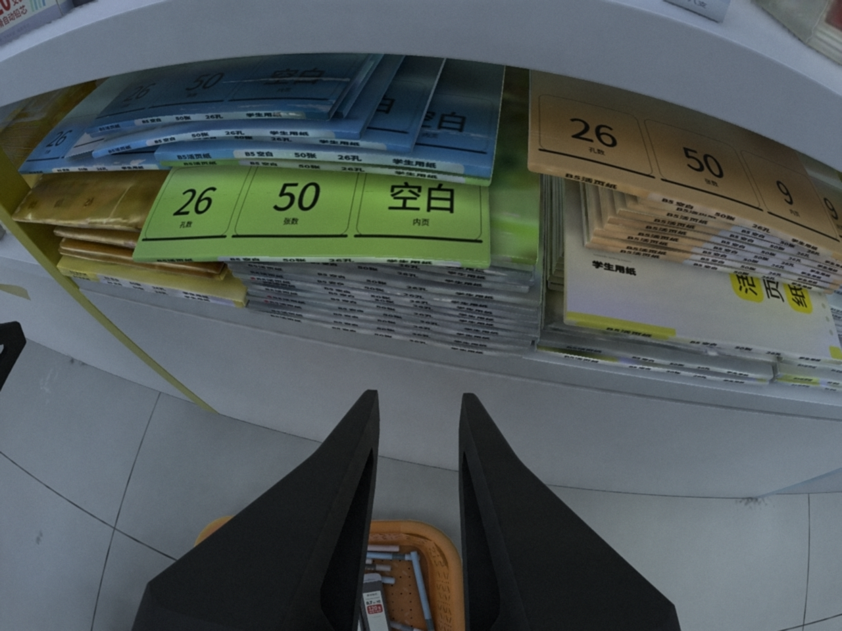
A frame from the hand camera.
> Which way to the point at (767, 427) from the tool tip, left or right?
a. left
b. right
b.
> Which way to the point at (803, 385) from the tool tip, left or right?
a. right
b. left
a.
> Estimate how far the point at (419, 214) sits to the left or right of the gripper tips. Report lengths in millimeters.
4 millimeters left.
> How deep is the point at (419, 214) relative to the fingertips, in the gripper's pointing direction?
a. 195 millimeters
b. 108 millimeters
b.
